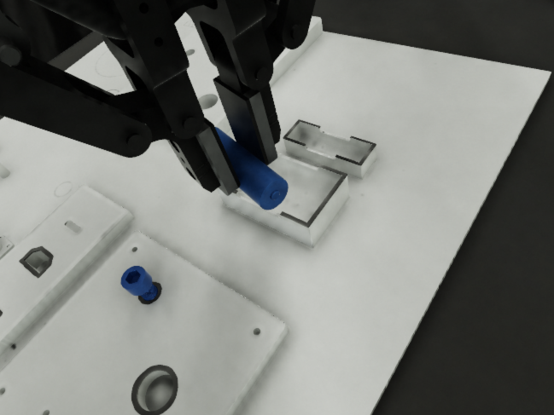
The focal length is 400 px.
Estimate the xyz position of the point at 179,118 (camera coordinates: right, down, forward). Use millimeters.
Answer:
(-31, -29, 129)

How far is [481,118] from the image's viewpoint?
0.246m

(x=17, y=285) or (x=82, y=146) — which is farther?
(x=82, y=146)

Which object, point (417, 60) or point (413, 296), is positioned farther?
point (417, 60)

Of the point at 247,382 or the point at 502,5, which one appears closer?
the point at 247,382

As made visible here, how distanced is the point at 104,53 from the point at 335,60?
0.768ft

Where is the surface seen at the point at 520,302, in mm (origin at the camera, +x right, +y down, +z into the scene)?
(110, 43, 184)

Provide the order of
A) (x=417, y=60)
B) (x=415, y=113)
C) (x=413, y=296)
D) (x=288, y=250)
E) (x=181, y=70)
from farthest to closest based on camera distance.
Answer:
(x=417, y=60) → (x=415, y=113) → (x=288, y=250) → (x=413, y=296) → (x=181, y=70)

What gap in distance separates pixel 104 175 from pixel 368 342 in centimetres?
21.1

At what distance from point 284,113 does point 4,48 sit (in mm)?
209

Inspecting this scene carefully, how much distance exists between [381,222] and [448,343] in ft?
0.220

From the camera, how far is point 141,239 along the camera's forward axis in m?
0.232

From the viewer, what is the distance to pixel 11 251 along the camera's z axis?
0.248 metres

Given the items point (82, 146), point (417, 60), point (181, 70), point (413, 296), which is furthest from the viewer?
point (82, 146)

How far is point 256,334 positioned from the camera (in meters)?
0.188

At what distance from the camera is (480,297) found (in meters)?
0.189

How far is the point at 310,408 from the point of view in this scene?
0.169 m

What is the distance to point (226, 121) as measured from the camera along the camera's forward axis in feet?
0.916

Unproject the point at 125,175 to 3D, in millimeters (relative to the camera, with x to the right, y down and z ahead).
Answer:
(-106, -23, 282)

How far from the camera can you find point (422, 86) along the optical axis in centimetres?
27.3

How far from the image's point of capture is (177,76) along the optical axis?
0.120 metres

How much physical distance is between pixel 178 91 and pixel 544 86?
235mm

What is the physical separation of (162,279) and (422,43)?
256 millimetres
